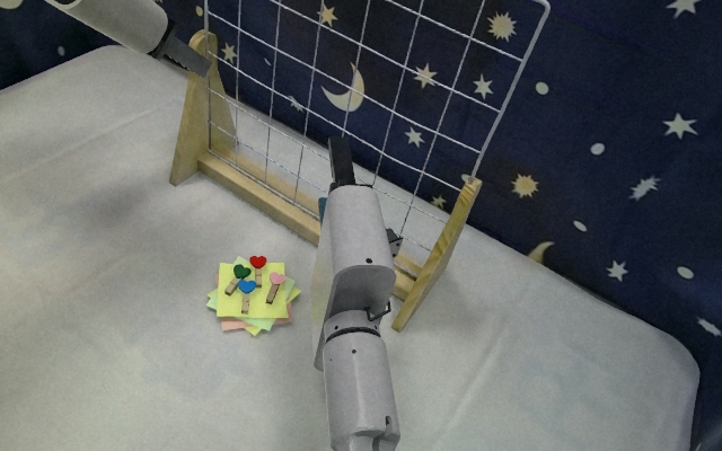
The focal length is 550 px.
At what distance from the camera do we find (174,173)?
2.366ft

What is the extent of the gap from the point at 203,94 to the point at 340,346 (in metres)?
0.405

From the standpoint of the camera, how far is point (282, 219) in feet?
2.318

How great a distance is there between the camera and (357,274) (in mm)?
407

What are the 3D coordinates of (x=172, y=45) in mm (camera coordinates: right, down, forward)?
(-180, -172, 521)

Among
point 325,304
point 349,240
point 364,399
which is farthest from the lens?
point 325,304

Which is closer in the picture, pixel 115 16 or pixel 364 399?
pixel 364 399

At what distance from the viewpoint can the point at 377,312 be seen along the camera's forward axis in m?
0.449

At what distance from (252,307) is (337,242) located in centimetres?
23.4

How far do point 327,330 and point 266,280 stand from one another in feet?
0.715

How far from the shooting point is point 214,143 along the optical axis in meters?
0.755

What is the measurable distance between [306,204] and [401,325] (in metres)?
0.205

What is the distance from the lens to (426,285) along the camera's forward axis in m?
0.602

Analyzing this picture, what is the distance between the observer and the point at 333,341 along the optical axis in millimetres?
426

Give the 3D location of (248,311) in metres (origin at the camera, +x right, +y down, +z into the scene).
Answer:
(-0.125, 0.096, 0.609)

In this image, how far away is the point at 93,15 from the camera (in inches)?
16.22

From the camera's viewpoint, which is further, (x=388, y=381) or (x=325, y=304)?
(x=325, y=304)
